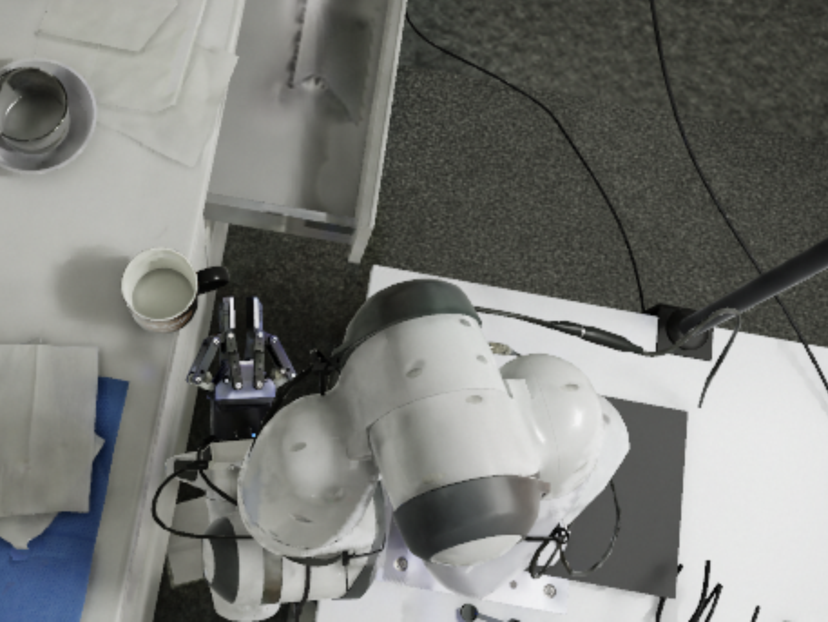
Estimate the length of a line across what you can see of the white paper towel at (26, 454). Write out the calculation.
True size ≈ 20.1 cm
Endpoints: (23, 514), (32, 344)
Size in pixels = √((32 − 23)² + (514 − 344)²) = 170 px
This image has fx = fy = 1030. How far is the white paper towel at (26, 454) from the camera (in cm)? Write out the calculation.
Distance from the camera = focal length × true size ÷ size in pixels = 1030 × 20.1 ÷ 170 = 121.8 cm
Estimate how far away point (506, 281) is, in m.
2.28
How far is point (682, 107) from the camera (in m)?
2.42
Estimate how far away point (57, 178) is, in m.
1.35
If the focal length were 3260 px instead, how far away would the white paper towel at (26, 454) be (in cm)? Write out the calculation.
Distance from the camera = focal length × true size ÷ size in pixels = 3260 × 20.1 ÷ 170 = 385.4 cm
